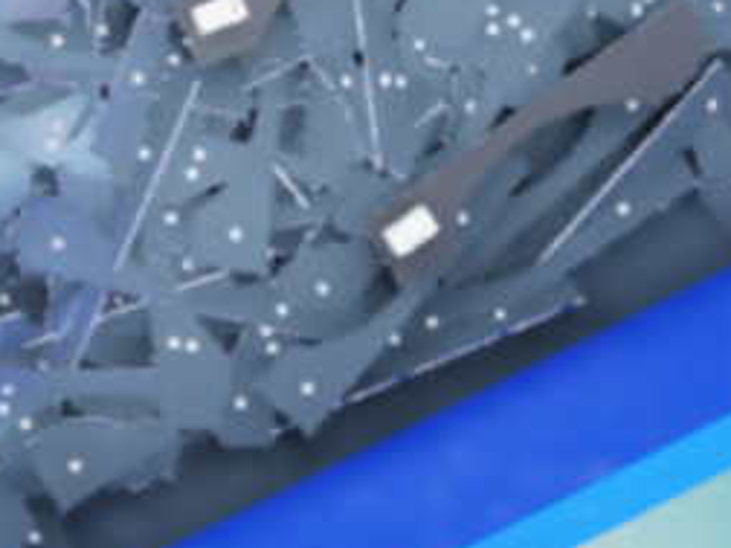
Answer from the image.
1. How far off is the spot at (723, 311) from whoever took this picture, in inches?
11 inches.
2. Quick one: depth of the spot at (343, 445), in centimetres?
29 centimetres.
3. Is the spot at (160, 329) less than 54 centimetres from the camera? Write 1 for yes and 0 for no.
1
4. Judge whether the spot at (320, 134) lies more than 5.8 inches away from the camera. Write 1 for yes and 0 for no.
1
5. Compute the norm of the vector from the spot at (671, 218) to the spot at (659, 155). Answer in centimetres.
1 centimetre.
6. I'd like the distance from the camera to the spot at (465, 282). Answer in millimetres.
296 millimetres.
